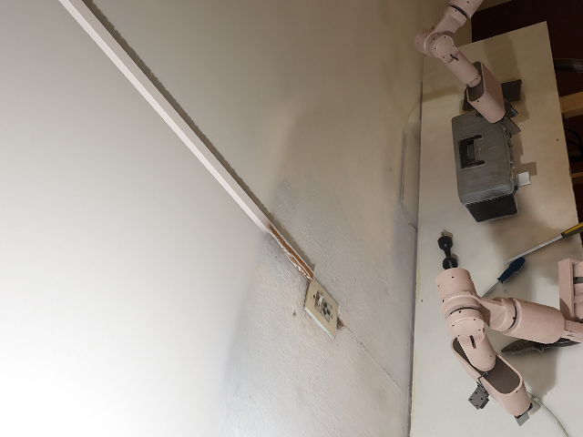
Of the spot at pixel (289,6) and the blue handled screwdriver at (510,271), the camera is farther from the blue handled screwdriver at (510,271).
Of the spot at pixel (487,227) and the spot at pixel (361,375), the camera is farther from the spot at pixel (487,227).
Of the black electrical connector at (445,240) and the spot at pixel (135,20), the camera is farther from the black electrical connector at (445,240).
